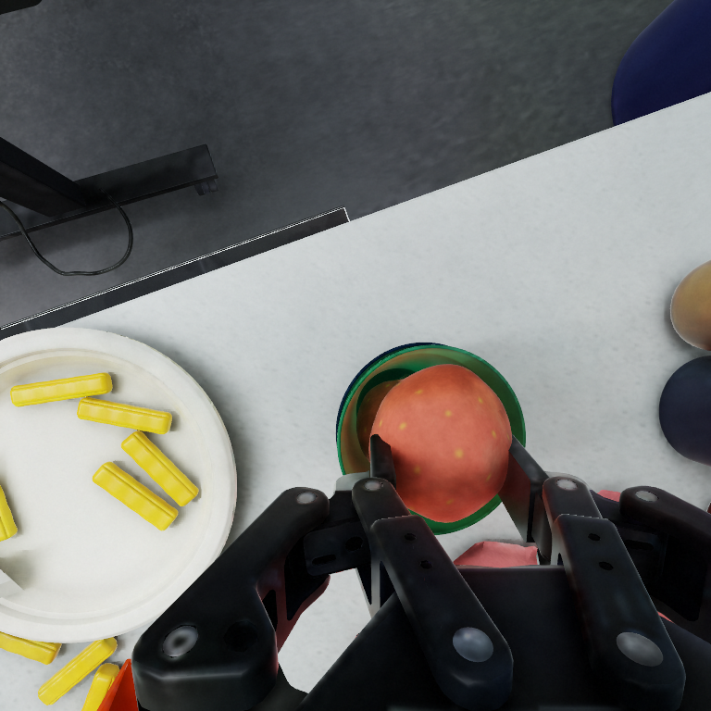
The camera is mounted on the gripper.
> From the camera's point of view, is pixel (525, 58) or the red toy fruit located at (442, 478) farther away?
pixel (525, 58)
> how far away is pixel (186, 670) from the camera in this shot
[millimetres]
70 millimeters
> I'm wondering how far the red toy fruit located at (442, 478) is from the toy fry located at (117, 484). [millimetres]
200 millimeters
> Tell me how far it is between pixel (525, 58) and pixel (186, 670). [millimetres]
1449 millimeters
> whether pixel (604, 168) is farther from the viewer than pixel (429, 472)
yes
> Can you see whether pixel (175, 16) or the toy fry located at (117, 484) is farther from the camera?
pixel (175, 16)
